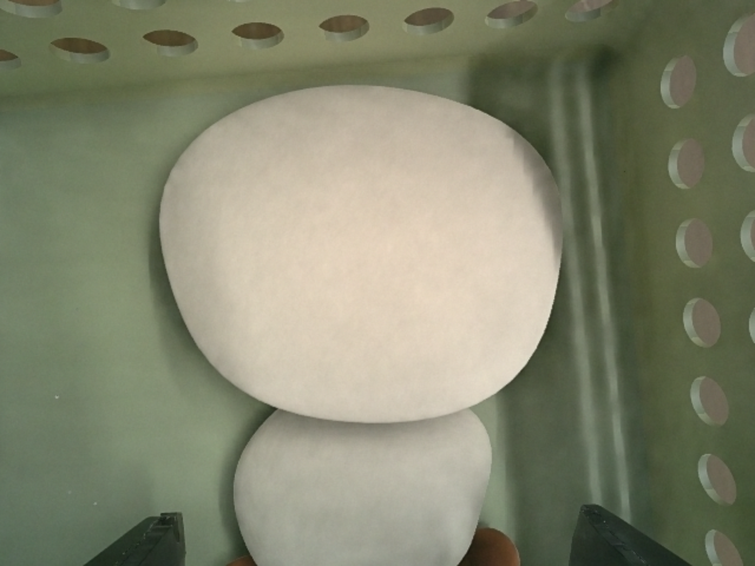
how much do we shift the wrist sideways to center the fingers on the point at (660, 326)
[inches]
2.4 to the right
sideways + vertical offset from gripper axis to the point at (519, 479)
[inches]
1.3 to the right, 0.5 down
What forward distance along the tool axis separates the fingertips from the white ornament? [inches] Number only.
0.9
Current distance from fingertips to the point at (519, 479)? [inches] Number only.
1.7
